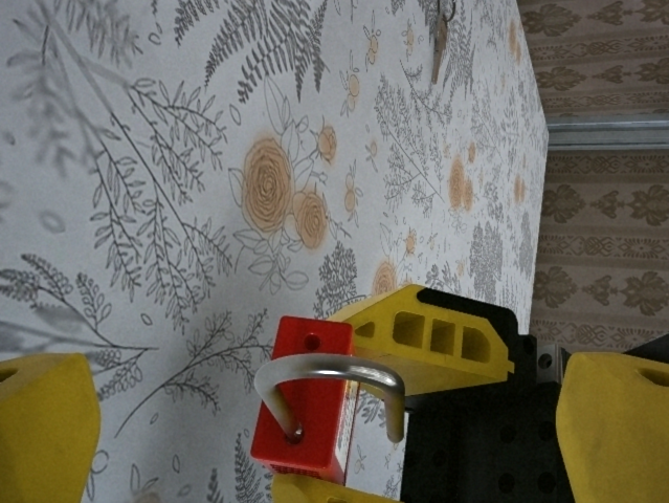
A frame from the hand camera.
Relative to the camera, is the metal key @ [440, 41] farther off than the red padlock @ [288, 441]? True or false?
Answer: true
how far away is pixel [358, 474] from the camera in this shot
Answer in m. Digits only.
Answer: 0.366
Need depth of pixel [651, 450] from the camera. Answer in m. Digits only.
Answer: 0.063
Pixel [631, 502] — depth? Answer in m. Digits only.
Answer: 0.068
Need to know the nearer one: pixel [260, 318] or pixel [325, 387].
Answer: pixel [325, 387]
